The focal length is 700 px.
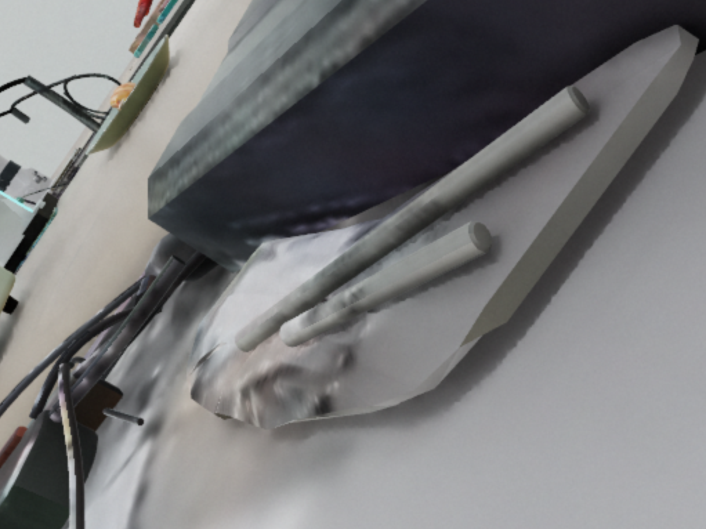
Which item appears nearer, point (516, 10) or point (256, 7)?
point (516, 10)

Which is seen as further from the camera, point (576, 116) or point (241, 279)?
point (241, 279)

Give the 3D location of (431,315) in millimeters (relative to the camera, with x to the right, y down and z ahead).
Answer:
(14, 9, 124)

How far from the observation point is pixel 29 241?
3.927ft

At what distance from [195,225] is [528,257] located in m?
0.15

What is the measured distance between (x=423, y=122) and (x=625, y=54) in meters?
0.05

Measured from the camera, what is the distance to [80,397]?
0.25 m

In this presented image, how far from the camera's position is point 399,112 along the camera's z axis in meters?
0.16

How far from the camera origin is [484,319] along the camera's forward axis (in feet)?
0.39

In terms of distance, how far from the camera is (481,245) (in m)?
0.12

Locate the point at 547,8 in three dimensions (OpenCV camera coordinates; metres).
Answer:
(0.034, -0.045, 0.125)

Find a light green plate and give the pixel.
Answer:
[131,111]

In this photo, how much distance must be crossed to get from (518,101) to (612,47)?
0.02 m

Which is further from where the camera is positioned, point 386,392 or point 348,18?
point 348,18

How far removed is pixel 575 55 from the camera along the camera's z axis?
0.432ft

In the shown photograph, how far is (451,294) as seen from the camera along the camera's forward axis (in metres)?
0.12

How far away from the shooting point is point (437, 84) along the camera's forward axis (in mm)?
148

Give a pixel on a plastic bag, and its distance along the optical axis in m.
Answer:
[458,245], 0.121 m

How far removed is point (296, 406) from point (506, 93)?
79mm
